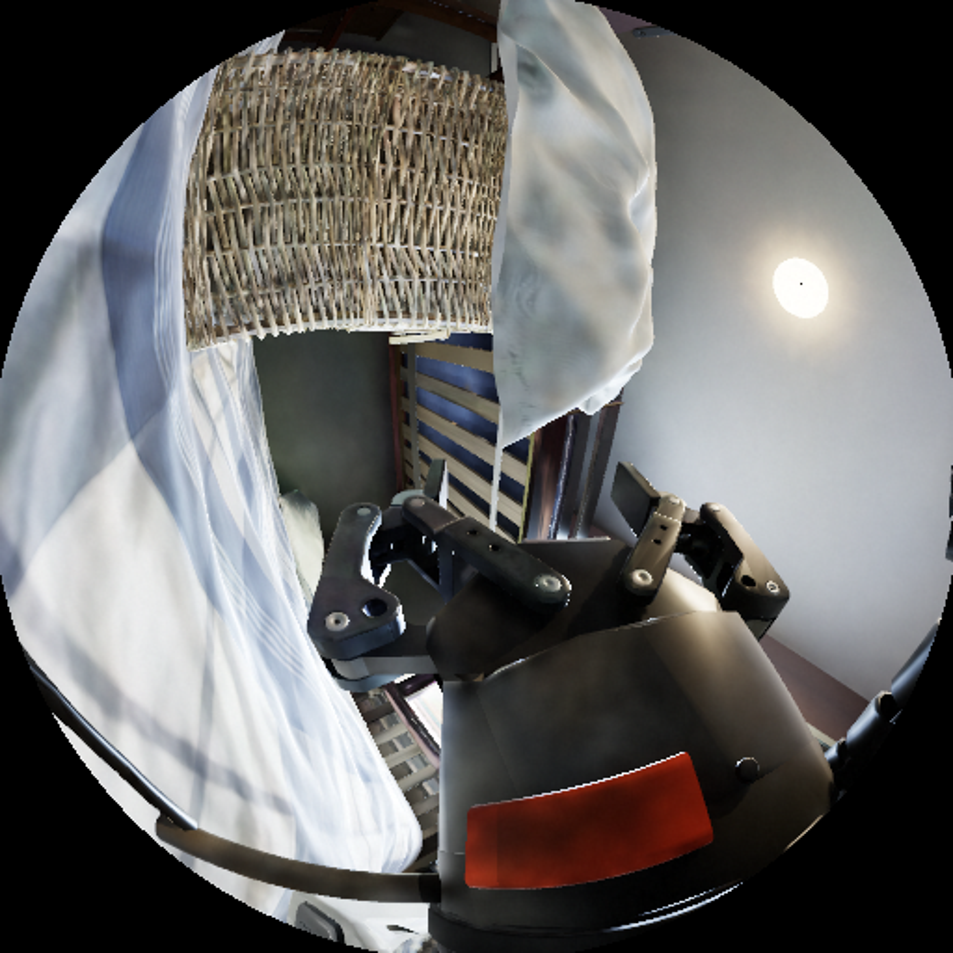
how far in front of the tool tip is point 432,280, along the approach
[centimetres] Format: JSON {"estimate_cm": 21.7}
Is the wicker laundry basket located at 278,244 inside 50 centimetres of the manipulator's finger tips? Format: JSON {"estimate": true}
What left-right and up-down translation of the end effector aligns it with point 432,280, leaving depth alone? [centimetres] Format: JSON Count left and up as positive. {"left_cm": 7.1, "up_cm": 11.6}
Gripper fingertips — closer to point 443,214 or point 566,161? Format: JSON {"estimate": "point 566,161"}
